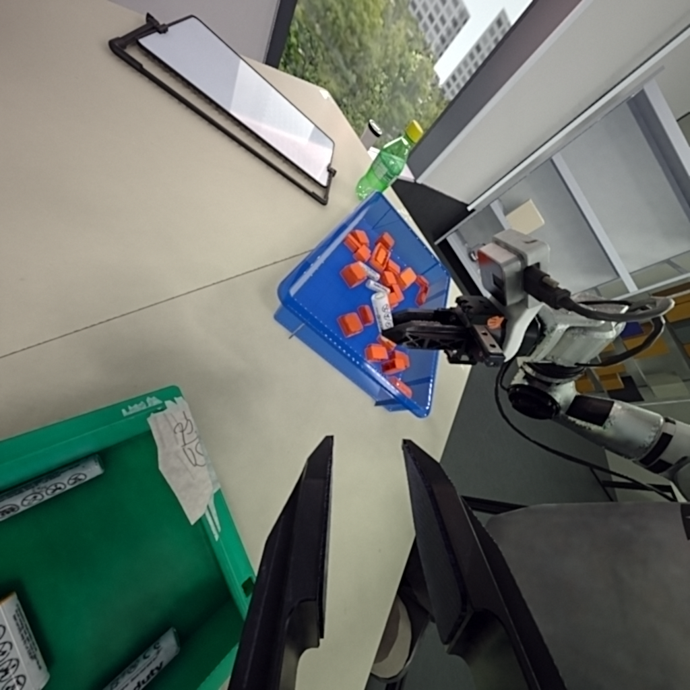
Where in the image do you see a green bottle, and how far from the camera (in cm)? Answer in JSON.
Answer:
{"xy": [379, 179], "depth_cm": 46.4}

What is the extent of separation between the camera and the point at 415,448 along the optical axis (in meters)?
0.089

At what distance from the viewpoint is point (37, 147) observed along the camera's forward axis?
20.4 cm

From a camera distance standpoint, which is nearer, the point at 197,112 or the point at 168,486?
the point at 168,486

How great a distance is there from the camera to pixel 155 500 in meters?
0.169

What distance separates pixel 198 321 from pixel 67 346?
0.090 m

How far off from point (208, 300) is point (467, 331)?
26.6 centimetres

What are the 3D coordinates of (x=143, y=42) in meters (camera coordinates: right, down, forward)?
(-0.270, -0.405, 0.301)

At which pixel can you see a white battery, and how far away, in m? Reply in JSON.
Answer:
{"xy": [385, 318], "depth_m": 0.209}

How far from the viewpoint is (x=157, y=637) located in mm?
148

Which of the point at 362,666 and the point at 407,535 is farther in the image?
the point at 407,535

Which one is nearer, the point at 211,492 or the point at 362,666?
the point at 211,492

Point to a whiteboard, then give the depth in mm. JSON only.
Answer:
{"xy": [312, 157], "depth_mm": 449}

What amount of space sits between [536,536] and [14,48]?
30.64 inches

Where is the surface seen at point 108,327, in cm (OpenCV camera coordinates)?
(-20.0, -1.5, 19.0)

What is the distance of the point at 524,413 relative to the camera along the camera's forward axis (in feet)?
1.139

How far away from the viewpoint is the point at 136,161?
0.825 ft

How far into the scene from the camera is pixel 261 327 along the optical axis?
270 millimetres

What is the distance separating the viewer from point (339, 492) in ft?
0.840

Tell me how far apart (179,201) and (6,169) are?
0.389 ft
